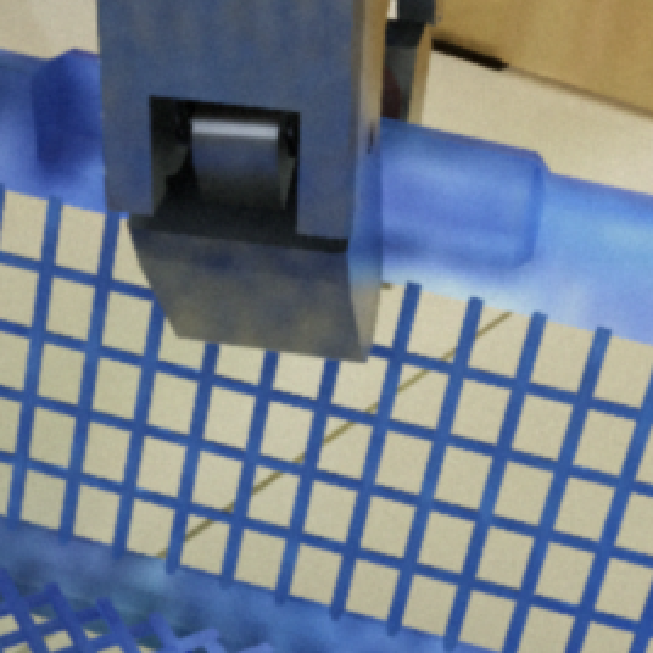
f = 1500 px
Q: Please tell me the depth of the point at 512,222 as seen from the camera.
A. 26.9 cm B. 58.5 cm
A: A
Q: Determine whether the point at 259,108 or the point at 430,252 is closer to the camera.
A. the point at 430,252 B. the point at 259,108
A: B
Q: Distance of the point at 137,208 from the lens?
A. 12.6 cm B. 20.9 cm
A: B
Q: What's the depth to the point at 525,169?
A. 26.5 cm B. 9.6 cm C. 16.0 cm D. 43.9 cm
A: A
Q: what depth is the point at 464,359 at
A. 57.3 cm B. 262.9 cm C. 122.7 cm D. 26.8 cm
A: D
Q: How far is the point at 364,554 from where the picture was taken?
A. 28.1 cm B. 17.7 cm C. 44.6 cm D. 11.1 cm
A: A
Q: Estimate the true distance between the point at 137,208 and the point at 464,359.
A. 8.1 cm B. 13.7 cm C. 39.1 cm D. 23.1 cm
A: A
